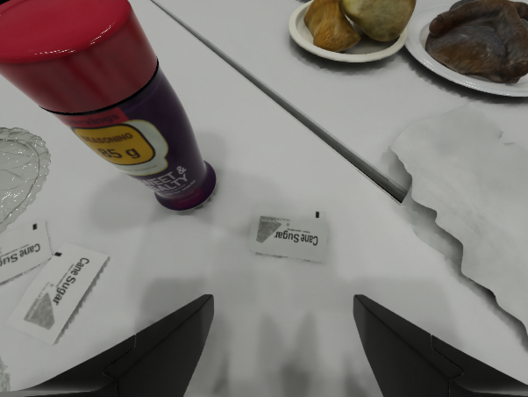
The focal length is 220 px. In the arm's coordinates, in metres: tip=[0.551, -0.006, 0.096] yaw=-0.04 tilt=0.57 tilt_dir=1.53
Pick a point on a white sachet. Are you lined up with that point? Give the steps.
White sachet: at (267, 236)
Spot straight below the gripper: (283, 305)
Offset right in the picture ≈ -0.012 m
Offset up in the picture ≈ 0.044 m
Picture right, in the arm's axes = (cos(yaw), sin(yaw)) = (cos(-0.04), sin(-0.04)) = (0.999, -0.040)
Picture up, in the arm's axes = (-sin(yaw), cos(yaw)) = (0.040, 0.999)
Move = offset right × picture right + offset up × picture up = -0.012 × (0.999, -0.040) + 0.044 × (0.040, 0.999) = (-0.010, 0.044) m
Goal = tip + move = (0.551, -0.006) + (-0.010, 0.044) = (0.541, 0.038) m
Distance to move = √((-0.010)² + 0.044²) = 0.045 m
Lined up (within 0.02 m)? 0.045 ≥ 0.02, so no
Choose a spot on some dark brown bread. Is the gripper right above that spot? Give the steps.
Dark brown bread: at (511, 26)
Spot straight below the gripper: (283, 305)
Offset right in the picture ≈ 0.234 m
Offset up in the picture ≈ 0.254 m
Picture right, in the arm's axes = (cos(yaw), sin(yaw)) = (cos(-0.04), sin(-0.04)) = (0.999, -0.040)
Picture up, in the arm's axes = (-sin(yaw), cos(yaw)) = (0.040, 0.999)
Move = offset right × picture right + offset up × picture up = 0.234 × (0.999, -0.040) + 0.254 × (0.040, 0.999) = (0.244, 0.244) m
Goal = tip + move = (0.551, -0.006) + (0.244, 0.244) = (0.795, 0.238) m
Distance to move = √(0.244² + 0.244²) = 0.345 m
Lined up (within 0.02 m)? 0.345 ≥ 0.02, so no
